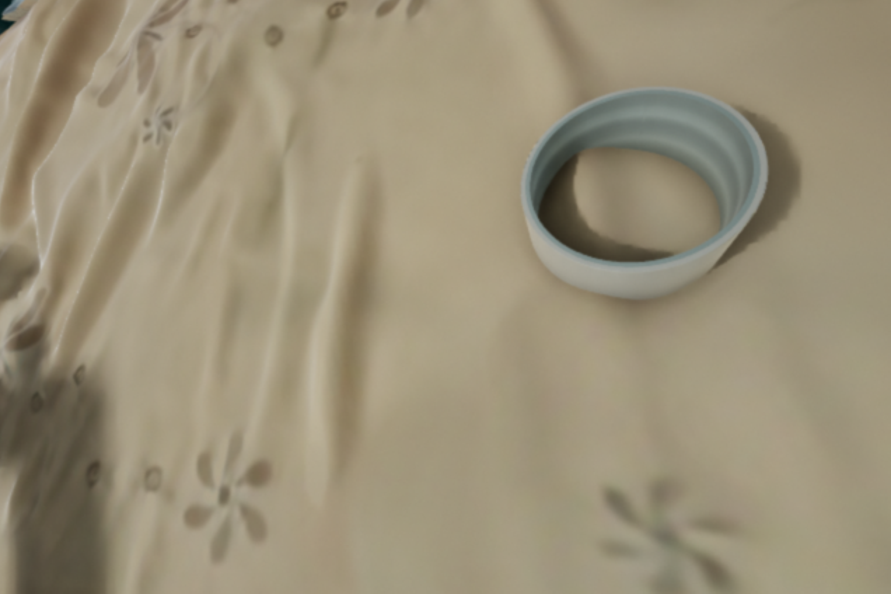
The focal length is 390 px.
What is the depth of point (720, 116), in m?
0.150
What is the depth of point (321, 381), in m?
0.214
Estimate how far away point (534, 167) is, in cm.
17.5
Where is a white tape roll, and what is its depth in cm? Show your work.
Position in the image: (692, 129)
Endpoints: (566, 113), (715, 262)
Size in the image = sqrt((715 - 566)**2 + (262 - 113)**2) = 211 px
True size ~ 8.6 cm
Distance from the camera = focal length * true size / size in the image = 390 * 8.6 / 211 = 15.9 cm
